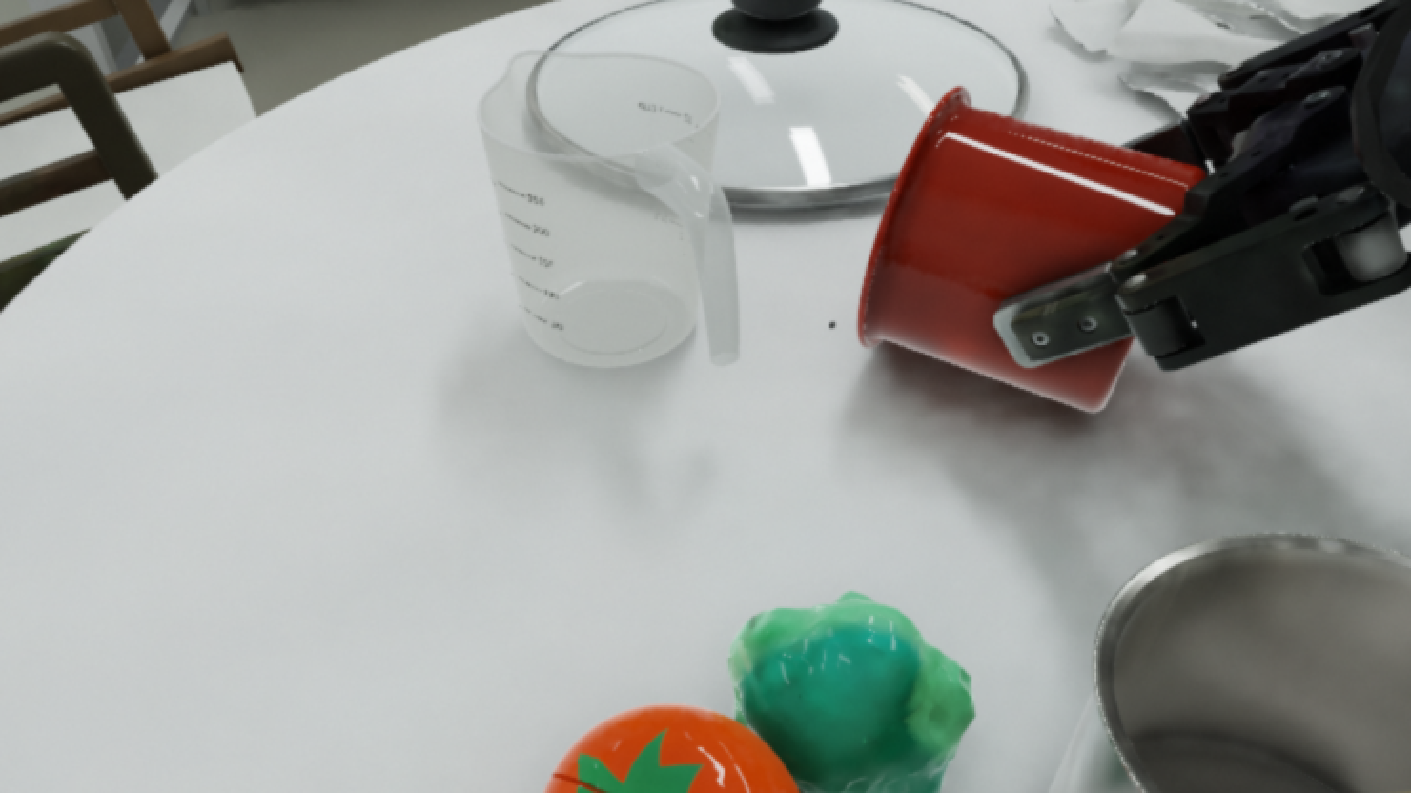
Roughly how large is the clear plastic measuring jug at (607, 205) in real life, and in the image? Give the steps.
True span ~ 11.3 cm
Opposite edges: (593, 53), (623, 365)
Span in pixels = sqrt((623 - 593)**2 + (365 - 53)**2) = 313 px
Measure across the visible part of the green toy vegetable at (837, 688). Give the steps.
True span ~ 5.7 cm
Opposite edges: (757, 614), (943, 785)
Span in pixels = sqrt((943 - 757)**2 + (785 - 614)**2) = 253 px
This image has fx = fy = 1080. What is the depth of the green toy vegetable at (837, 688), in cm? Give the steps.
Depth = focal length * true span / span in pixels = 1080 * 5.7 / 253 = 24.3 cm
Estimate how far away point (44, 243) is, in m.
1.193
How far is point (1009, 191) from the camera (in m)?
0.323
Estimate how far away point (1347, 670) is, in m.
0.242
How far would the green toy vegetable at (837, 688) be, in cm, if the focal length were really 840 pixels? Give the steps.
Depth = focal length * true span / span in pixels = 840 * 5.7 / 253 = 18.9 cm
